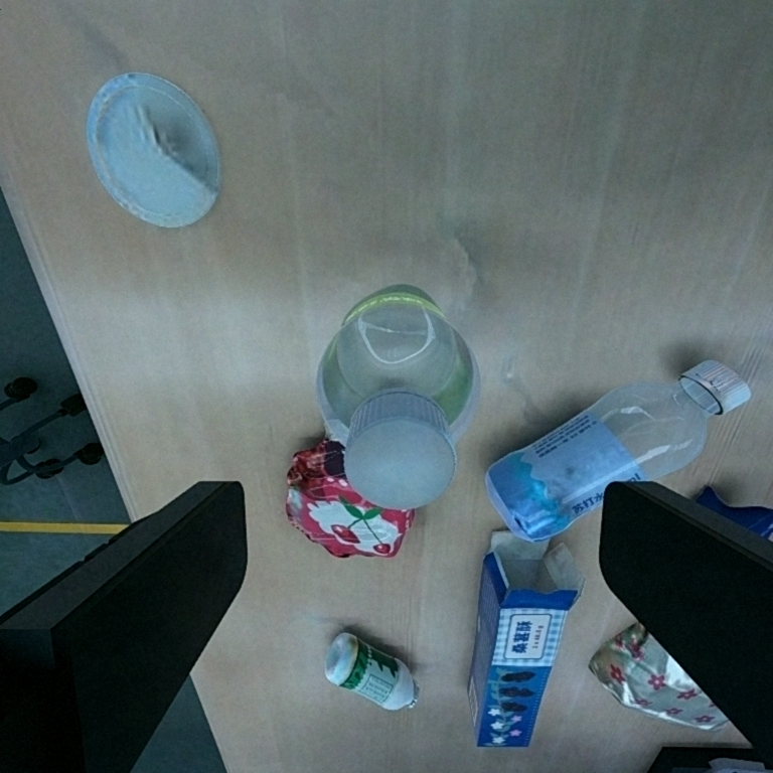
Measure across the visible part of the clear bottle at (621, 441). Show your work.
True size ≈ 14.6 cm
Edges: (496, 509), (710, 394)
Size in the image = √((710 − 496)² + (509 − 394)²) = 243 px
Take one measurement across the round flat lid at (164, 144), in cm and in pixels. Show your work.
True size ≈ 7.4 cm
Edges: (99, 177), (209, 122)
Size in the image = √((209 − 99)² + (177 − 122)²) = 123 px
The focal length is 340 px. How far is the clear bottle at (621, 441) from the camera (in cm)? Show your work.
Distance from the camera = focal length × true size / size in the image = 340 × 14.6 / 243 = 20.4 cm
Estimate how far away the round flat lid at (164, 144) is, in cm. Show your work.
Distance from the camera = focal length × true size / size in the image = 340 × 7.4 / 123 = 20.5 cm
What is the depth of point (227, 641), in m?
0.370
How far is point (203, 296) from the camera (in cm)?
22.9
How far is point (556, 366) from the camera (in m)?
0.243
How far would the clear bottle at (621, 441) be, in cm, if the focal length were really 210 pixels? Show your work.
Distance from the camera = focal length × true size / size in the image = 210 × 14.6 / 243 = 12.6 cm
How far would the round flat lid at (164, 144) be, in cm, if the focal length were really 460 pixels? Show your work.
Distance from the camera = focal length × true size / size in the image = 460 × 7.4 / 123 = 27.7 cm
